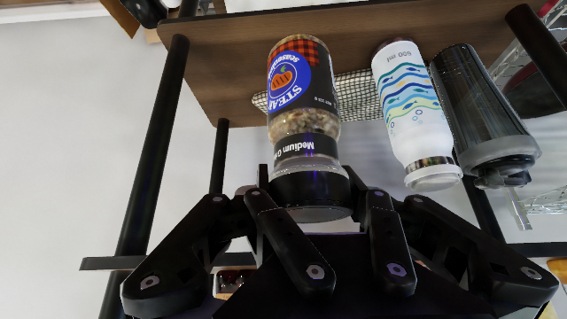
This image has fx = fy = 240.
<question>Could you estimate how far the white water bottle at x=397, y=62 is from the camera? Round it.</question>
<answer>approx. 38 centimeters</answer>
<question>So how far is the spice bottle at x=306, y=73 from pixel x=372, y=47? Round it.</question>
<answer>approx. 33 centimeters</answer>
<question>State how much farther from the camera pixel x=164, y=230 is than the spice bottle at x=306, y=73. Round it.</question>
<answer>approx. 47 centimeters</answer>
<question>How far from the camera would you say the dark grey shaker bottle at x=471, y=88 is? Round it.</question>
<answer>approx. 37 centimeters</answer>
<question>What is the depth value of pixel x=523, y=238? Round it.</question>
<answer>approx. 56 centimeters</answer>
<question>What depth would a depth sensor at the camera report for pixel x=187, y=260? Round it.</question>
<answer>approx. 8 centimeters</answer>
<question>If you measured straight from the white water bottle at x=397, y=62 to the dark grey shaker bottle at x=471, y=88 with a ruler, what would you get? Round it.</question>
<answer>approx. 12 centimeters</answer>
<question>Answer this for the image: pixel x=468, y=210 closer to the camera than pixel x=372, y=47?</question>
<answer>no</answer>
